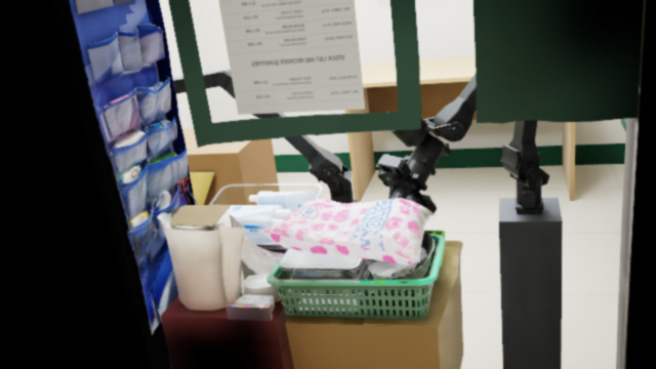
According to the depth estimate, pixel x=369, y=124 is 3.5 feet from the camera.
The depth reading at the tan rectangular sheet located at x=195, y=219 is 4.2 feet.
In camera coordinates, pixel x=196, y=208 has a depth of 4.4 feet.
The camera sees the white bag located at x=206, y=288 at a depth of 4.2 feet.
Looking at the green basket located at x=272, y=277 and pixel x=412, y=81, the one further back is the green basket located at x=272, y=277.
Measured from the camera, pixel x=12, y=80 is 3.9 feet away.
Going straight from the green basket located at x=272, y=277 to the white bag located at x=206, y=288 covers 0.5 feet.
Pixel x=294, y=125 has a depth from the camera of 3.6 feet.
